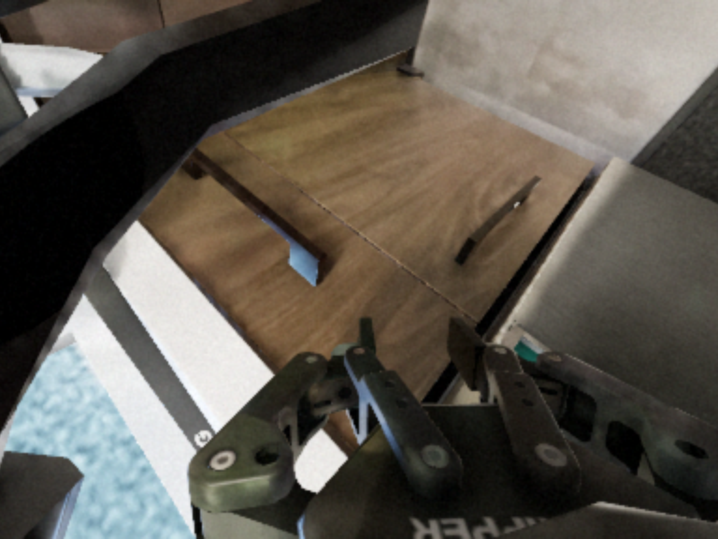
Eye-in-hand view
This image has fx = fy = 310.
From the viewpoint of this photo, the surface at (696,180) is sixty centimetres away.
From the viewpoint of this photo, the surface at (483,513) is six centimetres away.
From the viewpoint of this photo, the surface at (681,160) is sixty centimetres away.
